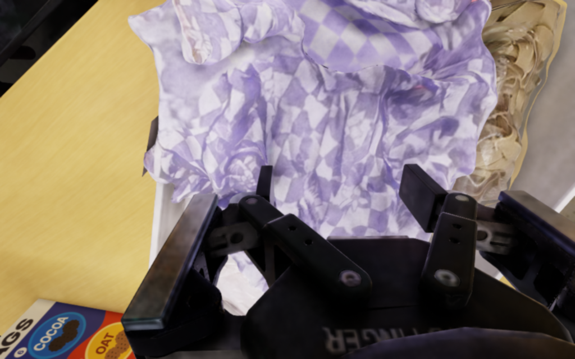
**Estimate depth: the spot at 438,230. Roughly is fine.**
9 cm

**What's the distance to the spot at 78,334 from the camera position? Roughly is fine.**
45 cm

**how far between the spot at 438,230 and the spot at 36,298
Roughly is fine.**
67 cm

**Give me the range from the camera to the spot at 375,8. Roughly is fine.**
15 cm

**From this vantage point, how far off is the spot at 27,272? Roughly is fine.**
46 cm

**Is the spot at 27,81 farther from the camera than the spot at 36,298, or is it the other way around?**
The spot at 36,298

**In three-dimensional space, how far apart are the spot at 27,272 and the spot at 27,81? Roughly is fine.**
34 cm

